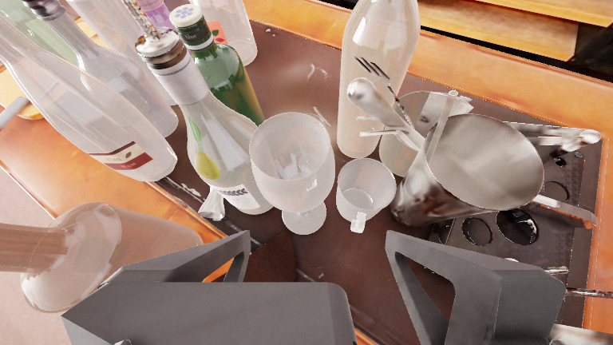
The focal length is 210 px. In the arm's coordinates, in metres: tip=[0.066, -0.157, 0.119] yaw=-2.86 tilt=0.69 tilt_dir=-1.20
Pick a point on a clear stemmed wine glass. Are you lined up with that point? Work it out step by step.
Clear stemmed wine glass: pixel (278, 146)
Where the gripper would land if lowered straight down: (321, 254)
Offset right in the image ≈ -0.041 m
Offset up in the image ≈ 0.102 m
Image right, in the arm's axes = (cos(yaw), sin(yaw)) = (cos(-2.86), sin(-2.86)) = (-0.961, -0.278)
Image up, in the arm's axes = (-sin(yaw), cos(yaw)) = (0.278, -0.961)
Move = offset right · image right + offset up · image up = -0.041 · (-0.961, -0.278) + 0.102 · (0.278, -0.961) = (0.068, -0.087) m
Target = tip + move = (0.066, -0.157) + (0.068, -0.087) = (0.134, -0.244) m
Distance to move = √(0.068² + (-0.087)²) = 0.110 m
Lined up (within 0.02 m)? 0.110 ≥ 0.02, so no
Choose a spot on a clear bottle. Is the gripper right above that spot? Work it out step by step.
Clear bottle: pixel (45, 73)
Where the gripper would land if lowered straight down: (321, 254)
Offset right in the image ≈ -0.267 m
Offset up in the image ≈ 0.159 m
Image right, in the arm's axes = (cos(yaw), sin(yaw)) = (cos(-2.86), sin(-2.86)) = (-0.961, -0.278)
Image up, in the arm's axes = (-sin(yaw), cos(yaw)) = (0.278, -0.961)
Move = offset right · image right + offset up · image up = -0.267 · (-0.961, -0.278) + 0.159 · (0.278, -0.961) = (0.301, -0.079) m
Target = tip + move = (0.066, -0.157) + (0.301, -0.079) = (0.367, -0.236) m
Distance to move = √(0.301² + (-0.079)²) = 0.311 m
Lined up (within 0.02 m)? 0.311 ≥ 0.02, so no
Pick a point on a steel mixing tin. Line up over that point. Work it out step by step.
Steel mixing tin: pixel (474, 168)
Where the gripper would land if lowered straight down: (321, 254)
Offset right in the image ≈ 0.174 m
Offset up in the image ≈ 0.084 m
Image right, in the arm's axes = (cos(yaw), sin(yaw)) = (cos(-2.86), sin(-2.86)) = (-0.961, -0.278)
Image up, in the arm's axes = (-sin(yaw), cos(yaw)) = (0.278, -0.961)
Move = offset right · image right + offset up · image up = 0.174 · (-0.961, -0.278) + 0.084 · (0.278, -0.961) = (-0.144, -0.129) m
Target = tip + move = (0.066, -0.157) + (-0.144, -0.129) = (-0.078, -0.286) m
Distance to move = √((-0.144)² + (-0.129)²) = 0.193 m
Lined up already (within 0.02 m)? 0.193 ≥ 0.02, so no
